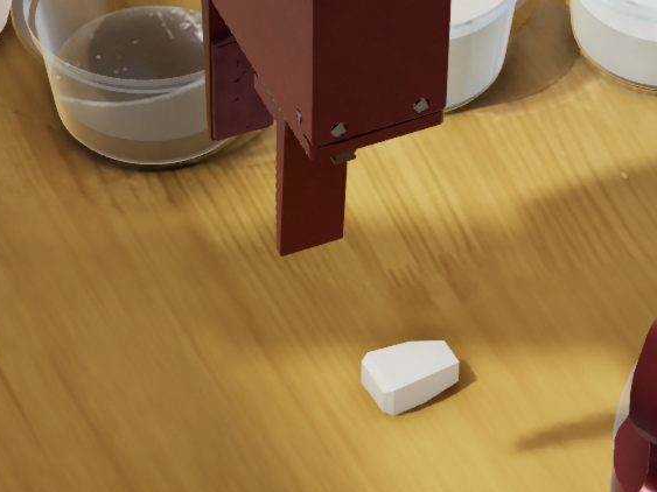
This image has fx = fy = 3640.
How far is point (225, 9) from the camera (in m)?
1.115
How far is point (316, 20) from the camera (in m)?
1.036
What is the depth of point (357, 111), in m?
1.069
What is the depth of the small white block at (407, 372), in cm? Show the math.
Actual size ≈ 3.4 cm
Endpoints: (366, 390), (453, 353)
Size in the image = √((453 - 366)² + (390 - 353)²) = 95 px
Distance = focal length · actual size / size in the image = 3640 · 3.4 / 95 = 130.3 cm
